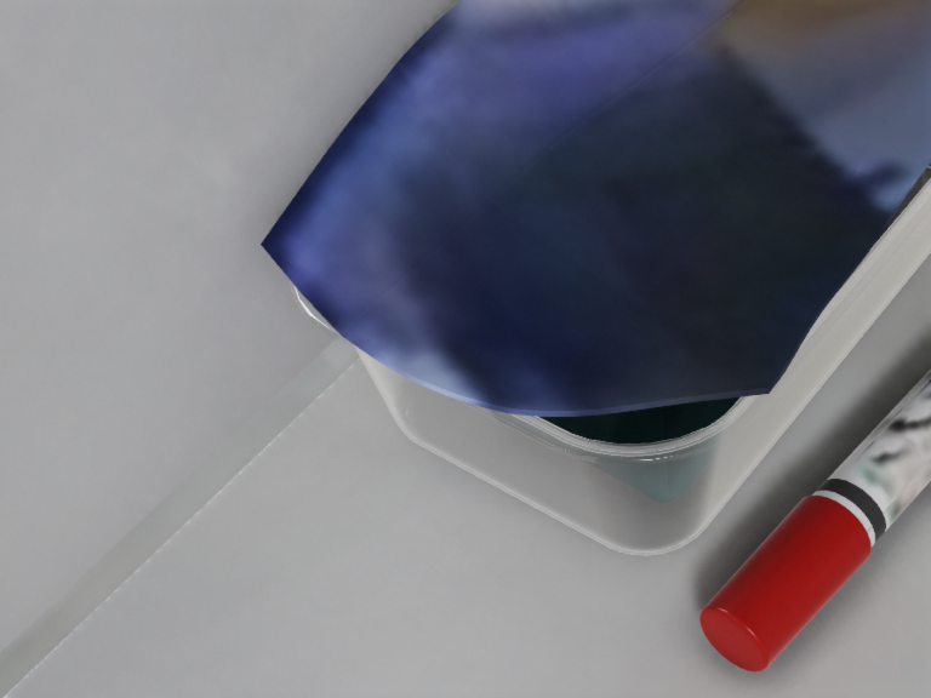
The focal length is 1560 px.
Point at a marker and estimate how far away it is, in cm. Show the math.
Location: (889, 461)
Opposite edges: (807, 495), (870, 553)
Size in pixels = √((870 − 807)² + (553 − 495)²) = 86 px
Real size ≈ 1.7 cm
Depth = focal length × real size / size in pixels = 1560 × 1.7 / 86 = 30.8 cm
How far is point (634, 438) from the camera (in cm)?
32.9
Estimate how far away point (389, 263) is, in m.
0.320
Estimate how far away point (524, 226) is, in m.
0.326
